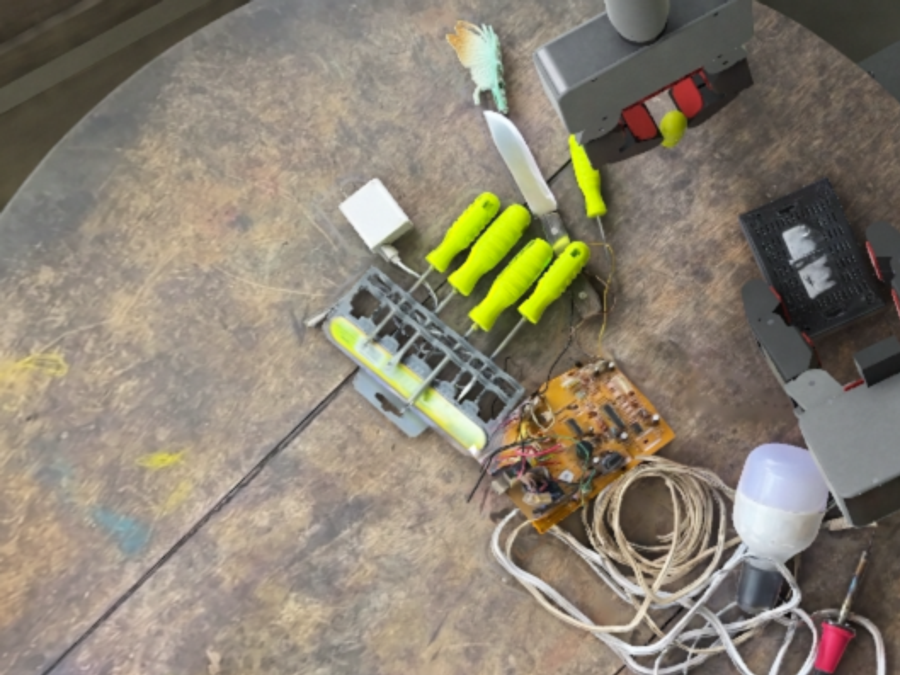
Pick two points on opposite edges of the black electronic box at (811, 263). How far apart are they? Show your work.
True span ≈ 13.9 cm
Endpoints: (781, 197), (842, 327)
Span in pixels = √((842 - 781)² + (327 - 197)²) = 144 px
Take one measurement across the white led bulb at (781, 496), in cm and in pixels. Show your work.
True span ≈ 10.5 cm
Endpoints: (762, 555), (798, 447)
Span in pixels = √((798 - 762)² + (555 - 447)²) = 114 px
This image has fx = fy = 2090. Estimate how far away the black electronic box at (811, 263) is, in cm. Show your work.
Distance = focal length × true span / span in pixels = 2090 × 13.9 / 144 = 201.7 cm
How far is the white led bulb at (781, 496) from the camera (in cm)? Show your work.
Distance = focal length × true span / span in pixels = 2090 × 10.5 / 114 = 192.5 cm
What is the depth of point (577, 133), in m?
1.777
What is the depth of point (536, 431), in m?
1.976
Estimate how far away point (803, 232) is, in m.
1.982
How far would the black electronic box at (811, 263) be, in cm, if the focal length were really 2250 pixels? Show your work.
Distance = focal length × true span / span in pixels = 2250 × 13.9 / 144 = 217.2 cm
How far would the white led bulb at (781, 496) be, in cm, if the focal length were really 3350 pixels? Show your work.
Distance = focal length × true span / span in pixels = 3350 × 10.5 / 114 = 308.6 cm
